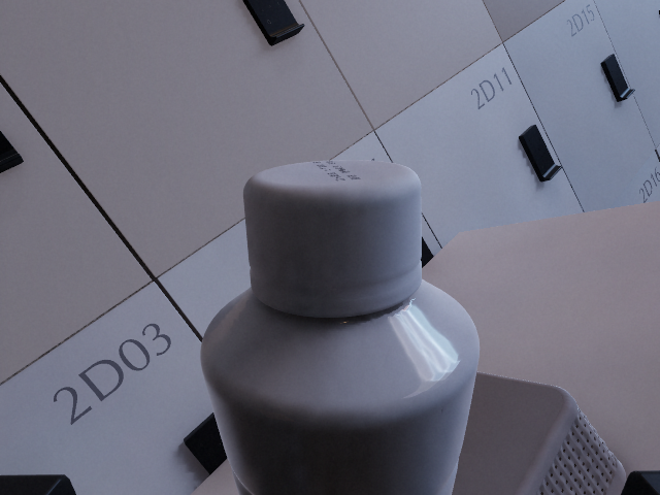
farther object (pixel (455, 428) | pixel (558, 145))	Pixel (558, 145)
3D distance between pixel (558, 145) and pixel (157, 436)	884 millimeters
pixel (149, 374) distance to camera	471 millimeters
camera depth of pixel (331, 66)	624 millimeters
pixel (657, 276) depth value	358 millimeters
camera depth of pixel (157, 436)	470 millimeters
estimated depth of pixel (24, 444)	413 millimeters
